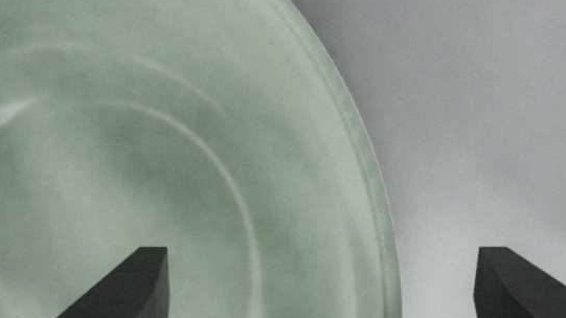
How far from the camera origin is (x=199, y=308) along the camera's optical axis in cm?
17.4

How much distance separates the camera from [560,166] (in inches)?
6.47

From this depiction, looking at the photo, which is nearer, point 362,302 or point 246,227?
point 362,302

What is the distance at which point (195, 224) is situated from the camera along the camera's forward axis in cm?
17.4

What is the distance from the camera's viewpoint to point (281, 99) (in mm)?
156

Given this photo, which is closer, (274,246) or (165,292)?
(165,292)

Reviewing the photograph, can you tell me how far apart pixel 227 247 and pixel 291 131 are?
29mm

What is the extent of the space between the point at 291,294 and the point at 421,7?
6.0 cm

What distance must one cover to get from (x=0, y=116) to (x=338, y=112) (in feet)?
0.310

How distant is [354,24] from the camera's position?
173mm

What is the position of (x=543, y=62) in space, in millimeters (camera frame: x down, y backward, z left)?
(-18, -165, -48)

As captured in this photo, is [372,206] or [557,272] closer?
[372,206]

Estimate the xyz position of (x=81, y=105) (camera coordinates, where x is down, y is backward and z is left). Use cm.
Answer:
(-1.1, -18.0, 4.1)

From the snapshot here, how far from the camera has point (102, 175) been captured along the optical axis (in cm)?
17.9

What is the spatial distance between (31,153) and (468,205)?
0.292 ft

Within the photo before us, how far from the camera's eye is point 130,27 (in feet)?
0.558

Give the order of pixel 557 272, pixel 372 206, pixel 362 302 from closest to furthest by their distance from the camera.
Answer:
pixel 372 206
pixel 362 302
pixel 557 272

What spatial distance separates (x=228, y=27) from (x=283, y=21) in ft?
0.116

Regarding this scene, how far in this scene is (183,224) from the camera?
175 millimetres

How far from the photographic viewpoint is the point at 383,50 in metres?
0.172

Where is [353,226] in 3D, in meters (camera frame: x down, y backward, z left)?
(0.011, -0.140, -0.011)

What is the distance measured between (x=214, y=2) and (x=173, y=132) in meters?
0.038

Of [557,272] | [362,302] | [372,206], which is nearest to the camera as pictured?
[372,206]
